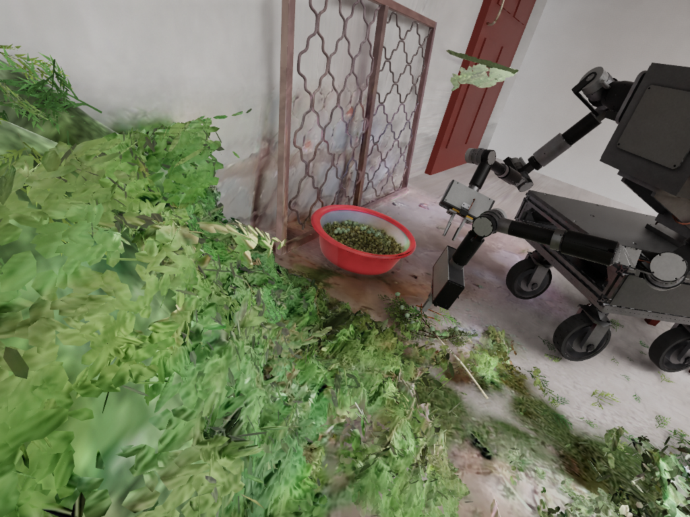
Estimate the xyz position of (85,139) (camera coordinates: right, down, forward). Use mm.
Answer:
(-450, -207, 726)

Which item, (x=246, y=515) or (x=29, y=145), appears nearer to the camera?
(x=29, y=145)

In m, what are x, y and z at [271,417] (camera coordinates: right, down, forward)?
(-0.118, 0.254, 0.666)

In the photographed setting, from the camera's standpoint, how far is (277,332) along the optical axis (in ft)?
2.423

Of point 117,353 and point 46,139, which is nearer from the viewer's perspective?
point 117,353

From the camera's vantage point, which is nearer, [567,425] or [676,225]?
[567,425]

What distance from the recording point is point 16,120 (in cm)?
68.0

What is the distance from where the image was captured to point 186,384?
0.546m

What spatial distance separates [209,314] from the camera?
60.9cm

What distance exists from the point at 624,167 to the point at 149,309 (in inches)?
50.02

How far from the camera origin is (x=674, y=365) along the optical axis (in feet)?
4.296

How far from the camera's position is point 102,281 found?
1.574 feet

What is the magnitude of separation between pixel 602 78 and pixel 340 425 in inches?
53.04

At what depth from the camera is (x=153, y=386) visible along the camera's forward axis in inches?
19.96

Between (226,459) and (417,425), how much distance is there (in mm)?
455

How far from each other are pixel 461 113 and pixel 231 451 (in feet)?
8.724

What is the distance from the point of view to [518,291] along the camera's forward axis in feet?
4.939
